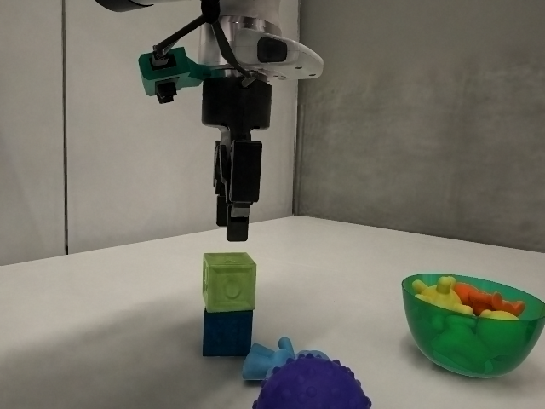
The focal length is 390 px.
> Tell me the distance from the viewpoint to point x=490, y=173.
around 1.149 metres
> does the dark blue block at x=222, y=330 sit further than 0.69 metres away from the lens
no
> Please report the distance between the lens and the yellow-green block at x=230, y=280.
around 0.426 metres
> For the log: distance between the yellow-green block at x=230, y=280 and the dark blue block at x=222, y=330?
around 0.059 metres
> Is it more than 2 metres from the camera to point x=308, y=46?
no
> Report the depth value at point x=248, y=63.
around 0.373 metres
